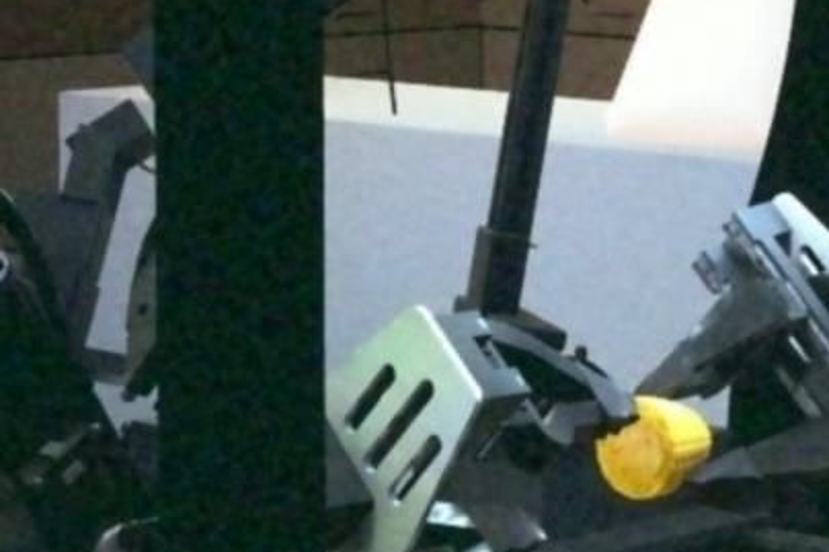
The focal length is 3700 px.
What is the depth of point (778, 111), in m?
2.211
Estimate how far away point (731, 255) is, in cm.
146.4
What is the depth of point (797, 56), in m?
2.202
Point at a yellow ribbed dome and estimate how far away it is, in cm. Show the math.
Position in the image: (665, 425)
Edges: (613, 488), (691, 410)
Apparent size = √((691 − 613)² + (488 − 410)²) = 110 px
Real size ≈ 4.1 cm
Distance from the camera = focal length × real size / apparent size = 3700 × 4.1 / 110 = 137.9 cm
